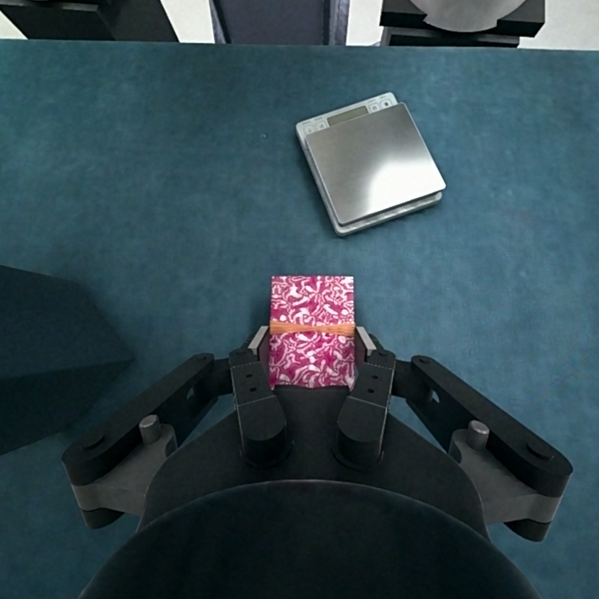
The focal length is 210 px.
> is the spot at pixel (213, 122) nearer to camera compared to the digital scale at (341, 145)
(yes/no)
no
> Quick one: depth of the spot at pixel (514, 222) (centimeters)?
roughly 19.4 cm
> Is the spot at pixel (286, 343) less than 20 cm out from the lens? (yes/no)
yes
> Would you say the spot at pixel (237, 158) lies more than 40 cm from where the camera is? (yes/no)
no
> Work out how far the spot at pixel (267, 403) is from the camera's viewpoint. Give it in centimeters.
roughly 6.6 cm
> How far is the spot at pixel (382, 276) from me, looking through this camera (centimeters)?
roughly 19.6 cm
